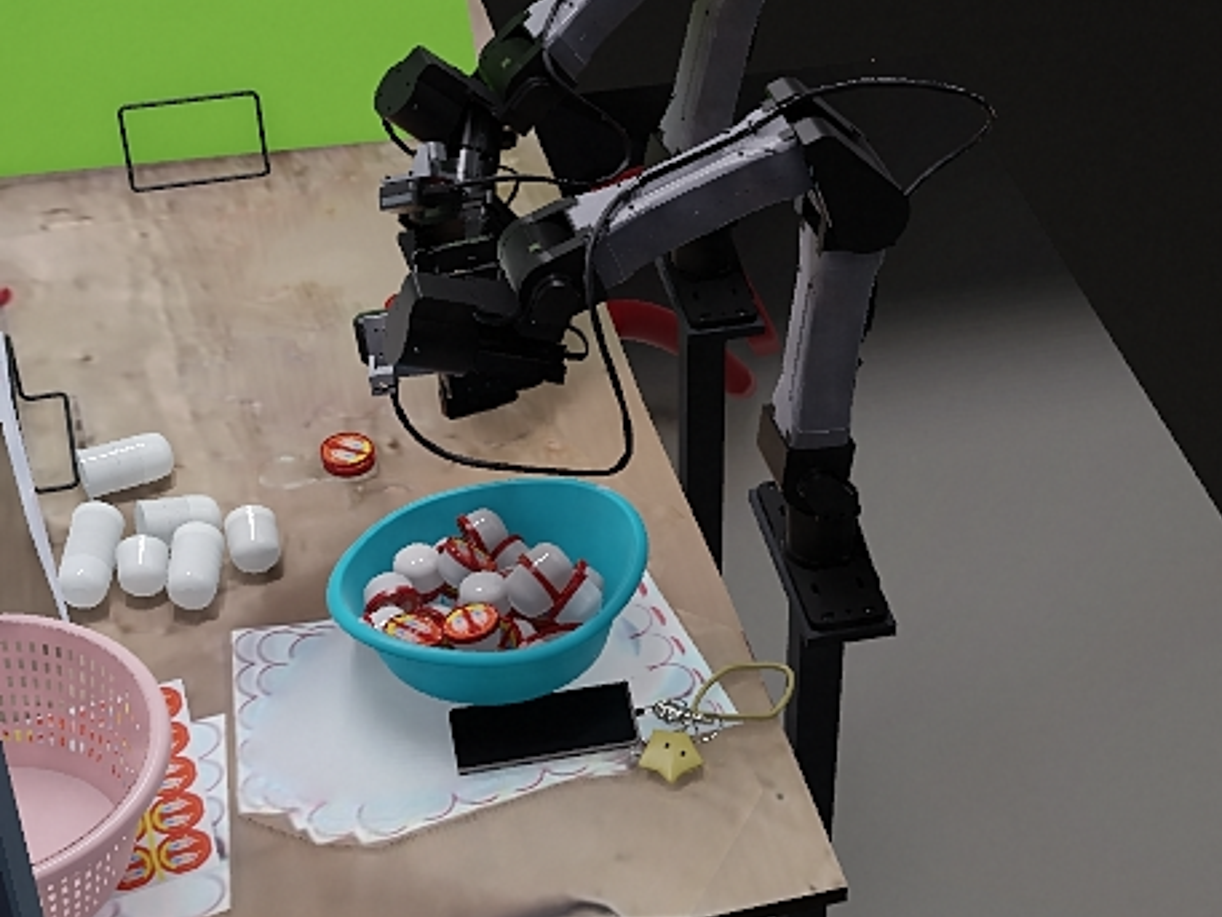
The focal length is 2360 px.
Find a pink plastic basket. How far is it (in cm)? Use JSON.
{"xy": [68, 790], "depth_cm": 190.2}
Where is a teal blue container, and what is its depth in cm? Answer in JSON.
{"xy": [573, 503], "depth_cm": 206.6}
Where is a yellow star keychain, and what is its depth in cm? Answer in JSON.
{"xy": [672, 763], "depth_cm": 191.3}
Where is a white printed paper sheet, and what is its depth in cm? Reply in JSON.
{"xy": [335, 773], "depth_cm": 191.9}
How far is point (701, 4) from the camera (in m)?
2.231
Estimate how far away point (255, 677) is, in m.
2.001
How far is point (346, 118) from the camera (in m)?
2.612
